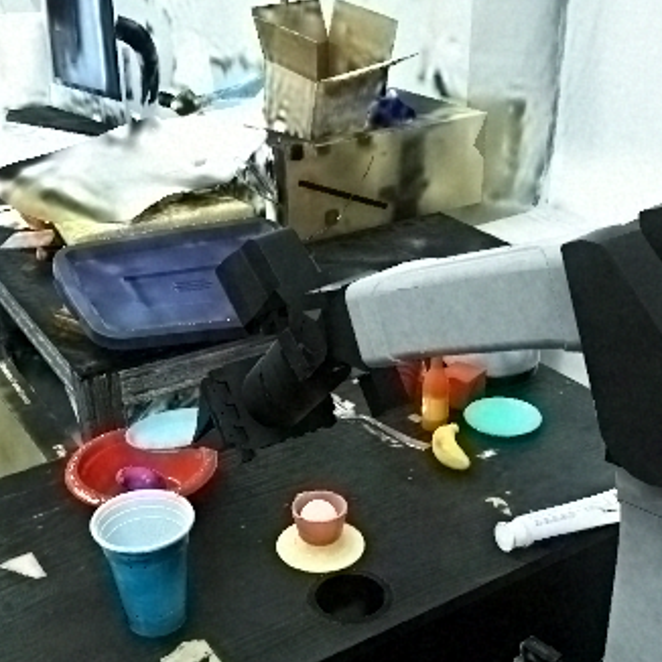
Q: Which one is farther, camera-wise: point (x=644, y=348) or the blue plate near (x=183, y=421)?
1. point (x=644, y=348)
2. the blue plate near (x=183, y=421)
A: 2.
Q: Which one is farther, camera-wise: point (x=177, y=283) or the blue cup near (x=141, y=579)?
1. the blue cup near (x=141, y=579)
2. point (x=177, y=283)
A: 2.
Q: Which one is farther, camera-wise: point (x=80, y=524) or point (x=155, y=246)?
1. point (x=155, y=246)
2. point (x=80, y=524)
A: 1.
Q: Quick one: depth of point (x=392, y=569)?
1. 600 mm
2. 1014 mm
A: 2.
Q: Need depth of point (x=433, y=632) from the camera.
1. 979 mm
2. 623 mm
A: 1.
